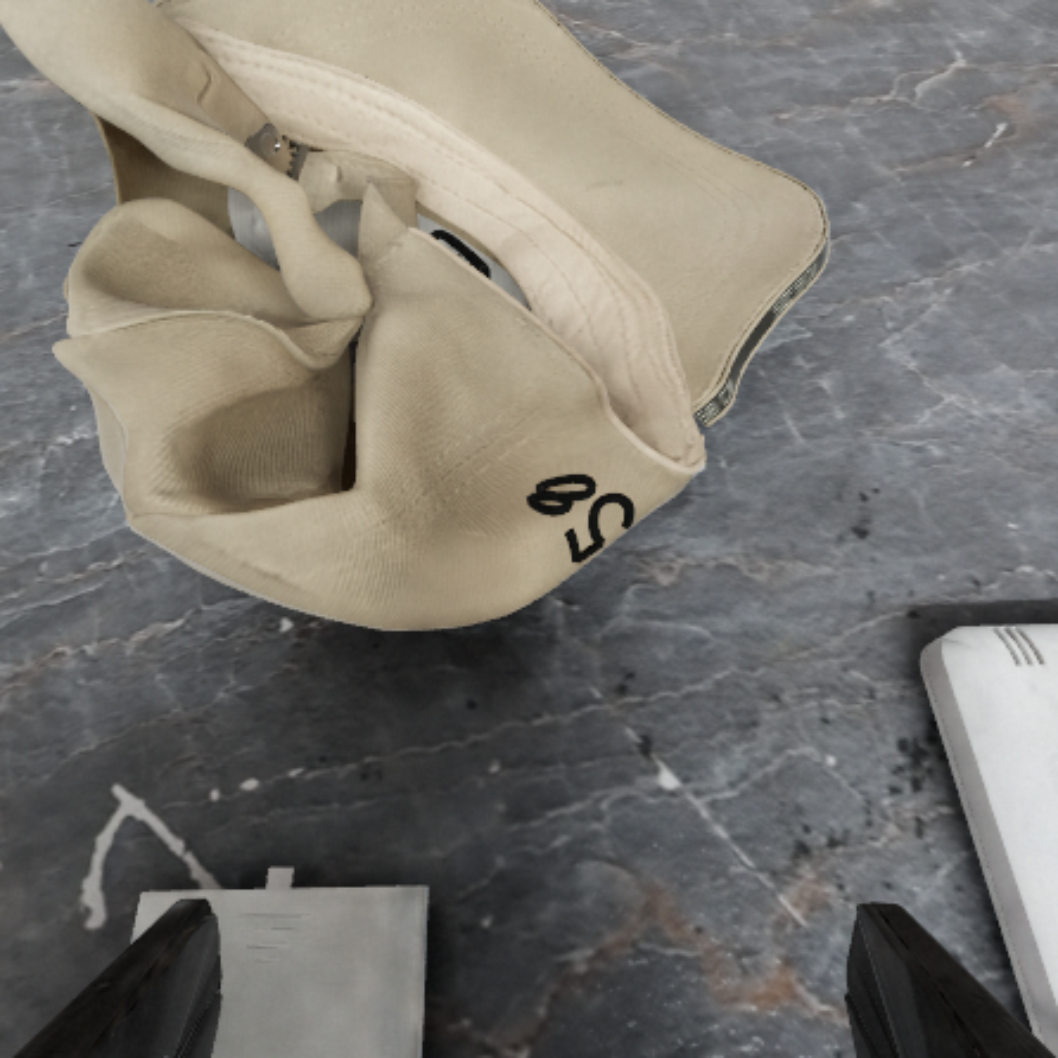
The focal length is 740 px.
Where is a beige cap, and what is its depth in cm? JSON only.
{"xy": [269, 212], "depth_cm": 17.6}
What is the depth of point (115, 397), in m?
0.137
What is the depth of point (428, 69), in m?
0.228
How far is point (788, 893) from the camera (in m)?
0.149
